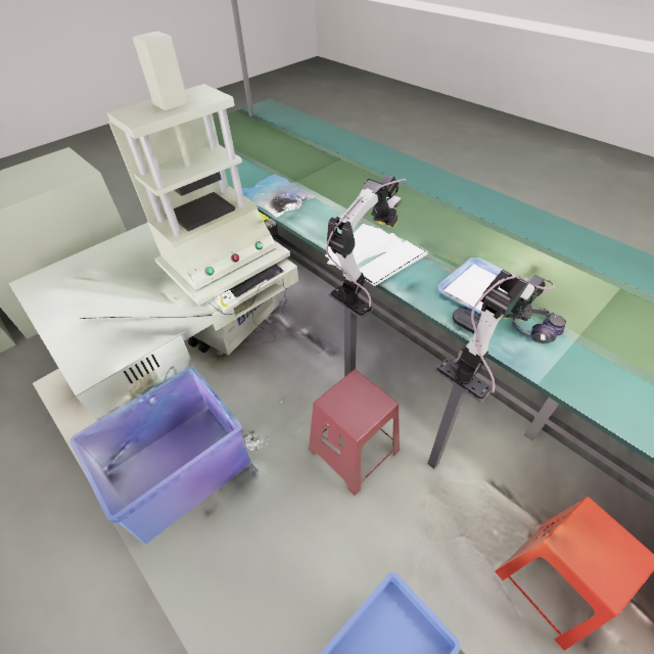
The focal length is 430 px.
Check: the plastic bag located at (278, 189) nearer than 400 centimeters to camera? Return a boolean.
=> true
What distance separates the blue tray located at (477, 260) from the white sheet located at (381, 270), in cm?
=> Just about 47 centimeters.
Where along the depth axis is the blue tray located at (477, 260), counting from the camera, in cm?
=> It's roughly 206 centimeters from the lens.
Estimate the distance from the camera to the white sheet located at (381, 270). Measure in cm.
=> 205 centimeters or so.
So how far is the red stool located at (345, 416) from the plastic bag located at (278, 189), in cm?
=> The distance is about 145 centimeters.
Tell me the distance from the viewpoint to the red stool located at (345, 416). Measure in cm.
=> About 186 centimeters from the camera.
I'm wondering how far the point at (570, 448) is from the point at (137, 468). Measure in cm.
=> Estimated: 226 centimeters.
